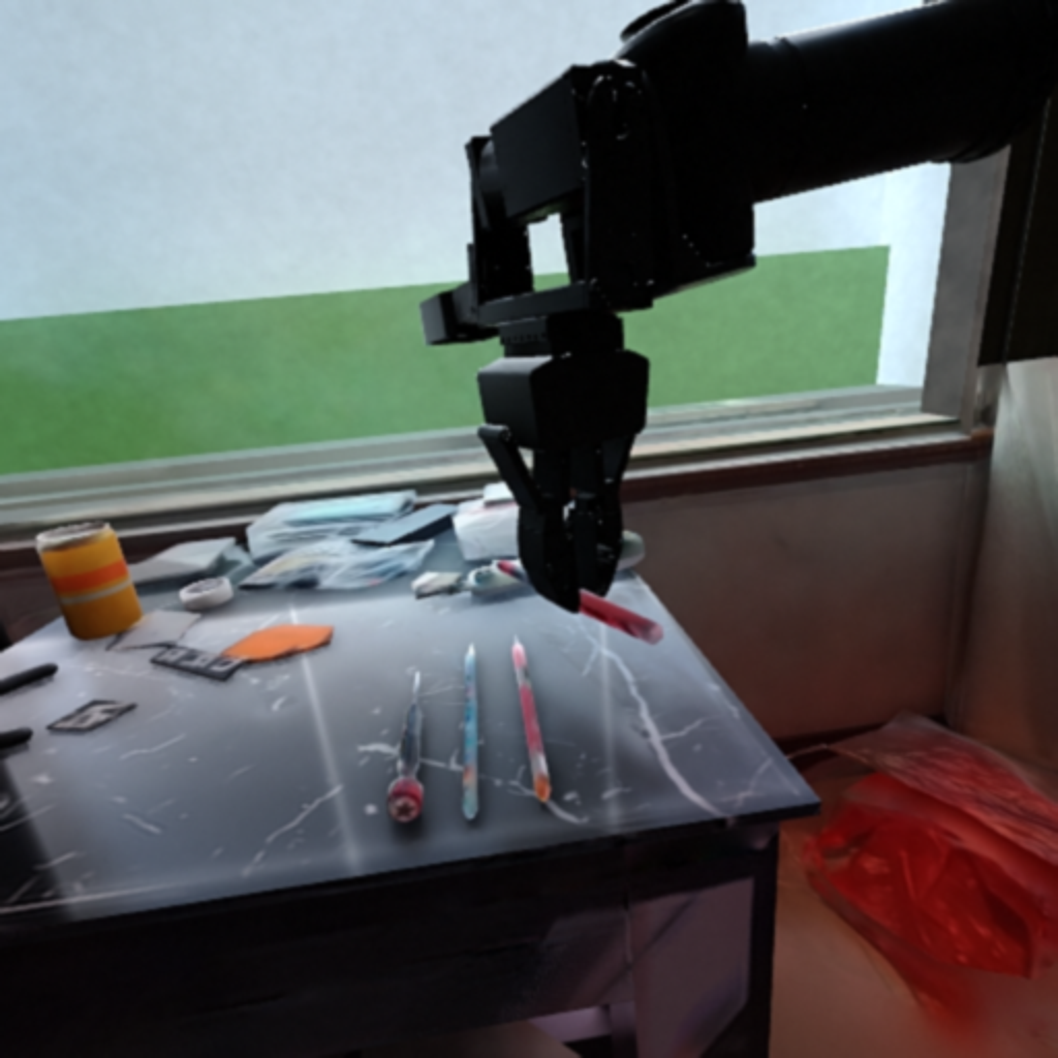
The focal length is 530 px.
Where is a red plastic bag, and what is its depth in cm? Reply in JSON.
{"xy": [988, 899], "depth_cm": 64.0}
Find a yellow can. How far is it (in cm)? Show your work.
Position in the image: (83, 594)
Endpoints: (71, 527), (109, 636)
Apparent size = sqrt((109 - 71)^2 + (636 - 527)^2) = 115 px
True size: about 10.4 cm
Distance = focal length * true size / apparent size = 530 * 10.4 / 115 = 47.9 cm
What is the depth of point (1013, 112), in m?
0.29
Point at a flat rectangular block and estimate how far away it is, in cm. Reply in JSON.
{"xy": [410, 527], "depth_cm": 63.7}
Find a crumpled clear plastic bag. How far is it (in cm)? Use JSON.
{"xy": [339, 573], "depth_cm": 53.9}
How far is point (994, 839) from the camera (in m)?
0.70
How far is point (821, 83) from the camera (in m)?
0.27
